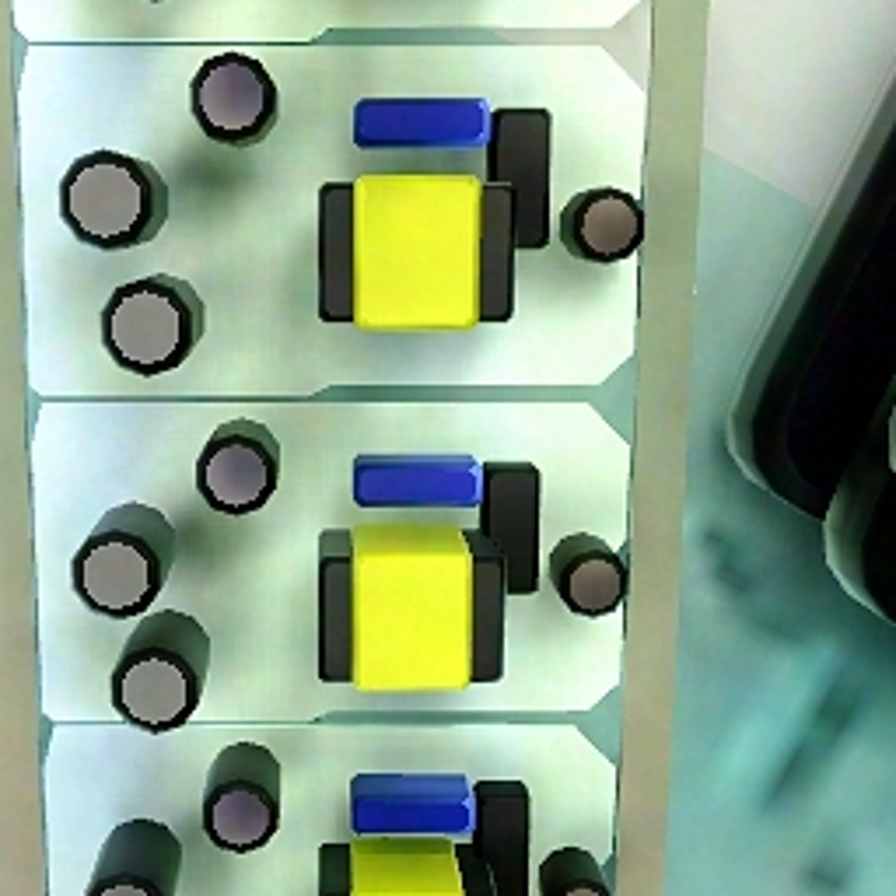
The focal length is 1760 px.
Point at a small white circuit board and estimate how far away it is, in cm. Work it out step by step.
Position in the image: (145, 894)
Opposite edges: (49, 892), (612, 892)
Size in pixels = 612 − 49 = 563 px
Real size ≈ 5.4 cm
Depth = focal length × real size ÷ size in pixels = 1760 × 5.4 ÷ 563 = 16.9 cm
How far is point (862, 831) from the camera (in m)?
0.169
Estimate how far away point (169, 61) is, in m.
0.151
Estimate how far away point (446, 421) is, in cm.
15.8
